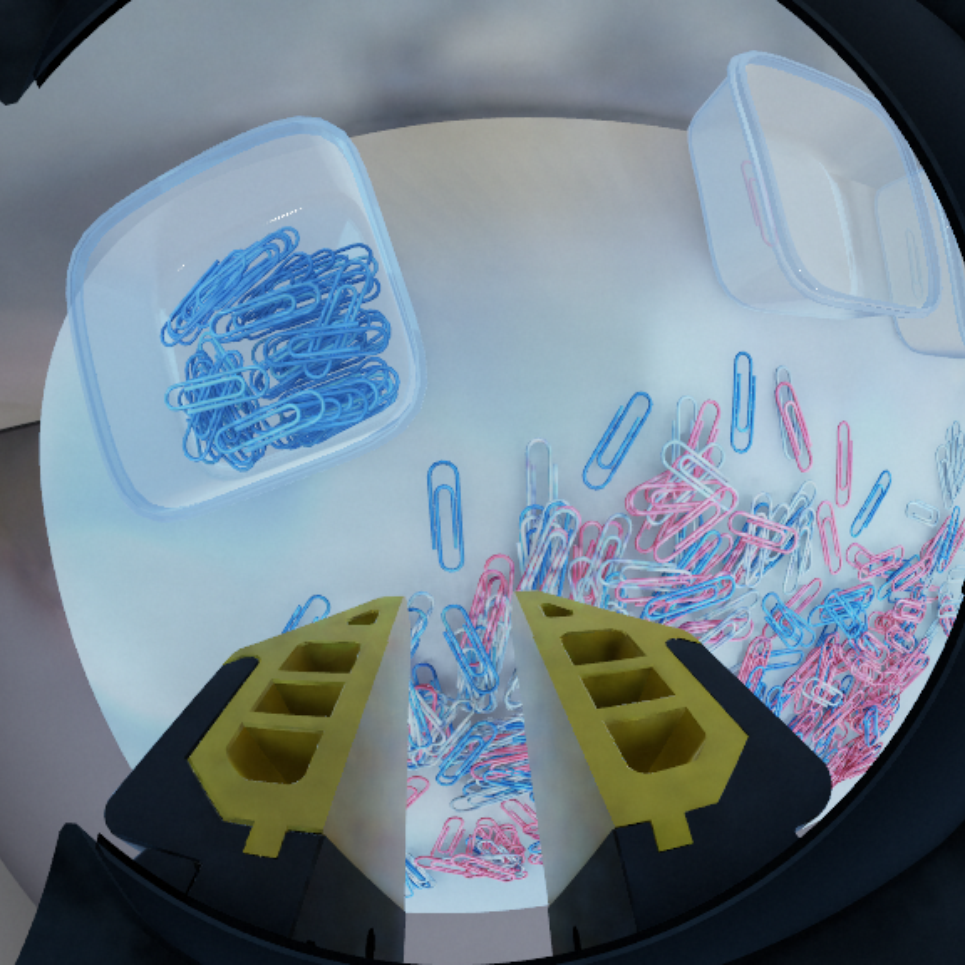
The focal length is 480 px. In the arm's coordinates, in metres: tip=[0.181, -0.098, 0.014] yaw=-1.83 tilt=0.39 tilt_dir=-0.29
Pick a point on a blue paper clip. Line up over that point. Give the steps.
Blue paper clip: pixel (458, 488)
Spot straight below the gripper: (454, 559)
Offset right in the picture: about 0.002 m
Offset up in the picture: about 0.020 m
Picture right, in the arm's axes = (cos(yaw), sin(yaw)) = (cos(-1.83), sin(-1.83)) = (-0.256, -0.967)
Picture up, in the arm's axes = (-sin(yaw), cos(yaw)) = (0.967, -0.256)
Move = offset right * picture right + offset up * picture up = 0.002 * (-0.256, -0.967) + 0.020 * (0.967, -0.256) = (0.019, -0.007) m
Target = tip + move = (0.181, -0.098) + (0.019, -0.007) = (0.200, -0.105) m
Distance to move = sqrt(0.019^2 + (-0.007)^2) = 0.02025 m
Lined up already (within 0.02 m)? 0.02025 >= 0.02, so no
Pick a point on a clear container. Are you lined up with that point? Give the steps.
Clear container: pixel (815, 240)
Spot straight below the gripper: (454, 559)
Offset right in the picture: about 0.127 m
Offset up in the picture: about 0.099 m
Picture right, in the arm's axes = (cos(yaw), sin(yaw)) = (cos(-1.83), sin(-1.83)) = (-0.256, -0.967)
Picture up, in the arm's axes = (-sin(yaw), cos(yaw)) = (0.967, -0.256)
Move = offset right * picture right + offset up * picture up = 0.127 * (-0.256, -0.967) + 0.099 * (0.967, -0.256) = (0.063, -0.148) m
Target = tip + move = (0.181, -0.098) + (0.063, -0.148) = (0.244, -0.246) m
Distance to move = sqrt(0.063^2 + (-0.148)^2) = 0.161 m
Lined up (within 0.02 m)? 0.161 >= 0.02, so no
